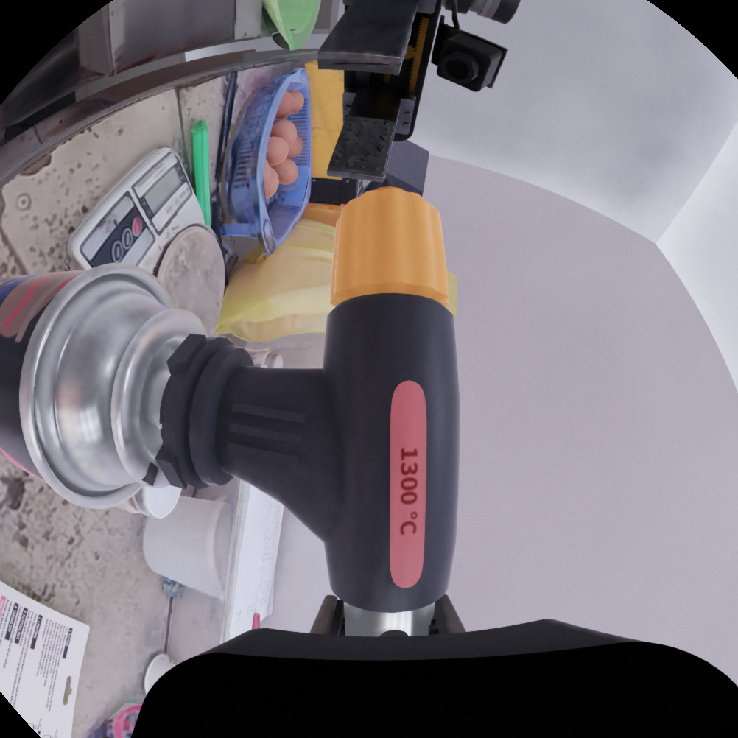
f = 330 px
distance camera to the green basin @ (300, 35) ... 38.6 centimeters
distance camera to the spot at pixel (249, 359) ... 7.8 centimeters
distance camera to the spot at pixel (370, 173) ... 11.8 centimeters
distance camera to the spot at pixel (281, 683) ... 1.4 centimeters
